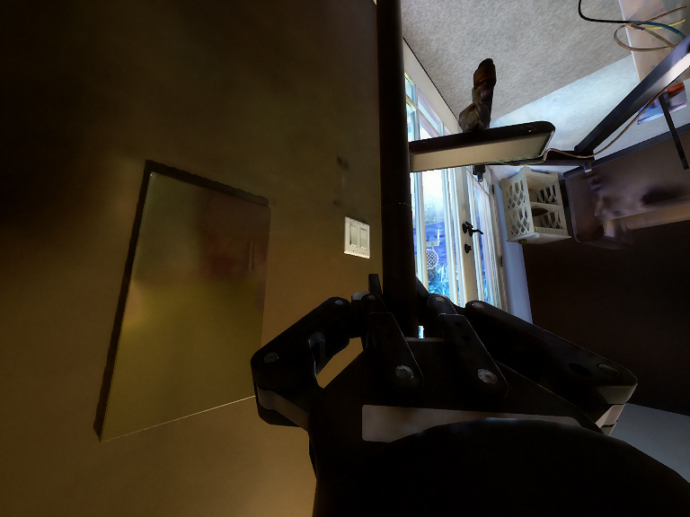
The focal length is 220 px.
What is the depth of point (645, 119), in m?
0.693
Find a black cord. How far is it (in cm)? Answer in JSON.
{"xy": [648, 22], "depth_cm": 36.7}
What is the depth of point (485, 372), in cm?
6.8
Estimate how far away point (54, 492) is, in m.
0.263
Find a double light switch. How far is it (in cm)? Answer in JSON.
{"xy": [347, 249], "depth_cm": 65.5}
